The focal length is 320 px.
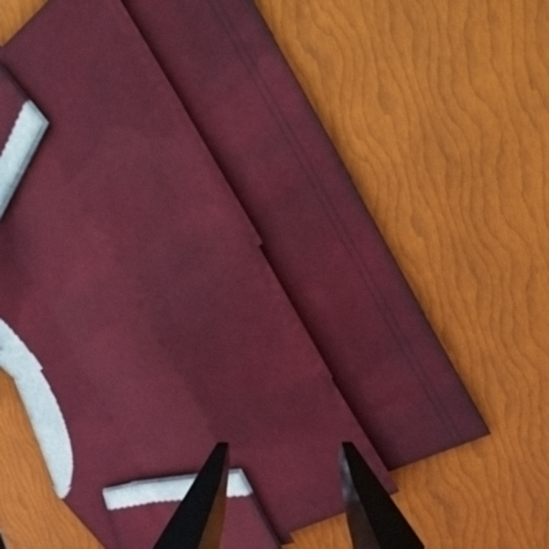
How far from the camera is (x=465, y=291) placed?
0.551ft

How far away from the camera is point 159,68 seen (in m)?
0.17

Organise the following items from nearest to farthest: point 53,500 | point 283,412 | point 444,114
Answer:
1. point 444,114
2. point 283,412
3. point 53,500

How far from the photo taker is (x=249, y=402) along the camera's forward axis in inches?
7.28

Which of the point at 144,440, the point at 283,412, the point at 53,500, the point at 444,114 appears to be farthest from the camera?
the point at 53,500

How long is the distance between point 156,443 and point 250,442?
66 millimetres

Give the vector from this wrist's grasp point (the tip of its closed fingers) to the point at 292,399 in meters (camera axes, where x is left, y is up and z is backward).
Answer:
(-0.007, -0.010, -0.072)

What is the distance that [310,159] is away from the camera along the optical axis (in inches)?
6.58

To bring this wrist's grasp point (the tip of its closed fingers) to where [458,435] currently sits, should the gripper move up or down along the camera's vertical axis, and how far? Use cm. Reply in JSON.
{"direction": "down", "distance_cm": 2.8}

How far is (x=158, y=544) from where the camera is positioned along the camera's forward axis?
7.3 cm

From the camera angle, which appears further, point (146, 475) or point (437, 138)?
point (146, 475)

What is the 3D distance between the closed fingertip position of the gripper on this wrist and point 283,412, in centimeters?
7.7

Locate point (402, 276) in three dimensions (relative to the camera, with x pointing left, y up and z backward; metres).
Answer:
(-0.066, -0.001, -0.168)

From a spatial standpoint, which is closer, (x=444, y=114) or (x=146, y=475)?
(x=444, y=114)

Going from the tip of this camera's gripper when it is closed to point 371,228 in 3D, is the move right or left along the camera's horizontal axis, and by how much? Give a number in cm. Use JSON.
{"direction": "right", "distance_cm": 4.7}

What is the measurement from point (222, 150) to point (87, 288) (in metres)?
0.12

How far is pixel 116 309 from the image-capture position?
0.636ft

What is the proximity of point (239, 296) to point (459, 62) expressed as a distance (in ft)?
0.51

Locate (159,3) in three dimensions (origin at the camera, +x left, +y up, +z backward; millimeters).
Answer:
(60, 141, -169)

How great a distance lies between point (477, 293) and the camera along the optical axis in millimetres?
167

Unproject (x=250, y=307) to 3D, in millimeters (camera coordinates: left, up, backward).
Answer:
(13, -18, -176)

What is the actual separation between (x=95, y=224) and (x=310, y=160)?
0.13 m

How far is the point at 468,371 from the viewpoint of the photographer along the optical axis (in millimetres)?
174

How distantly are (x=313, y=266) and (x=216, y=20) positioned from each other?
135mm

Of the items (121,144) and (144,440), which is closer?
(121,144)

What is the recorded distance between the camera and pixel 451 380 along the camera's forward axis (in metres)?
0.17

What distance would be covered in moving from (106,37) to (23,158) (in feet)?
0.27
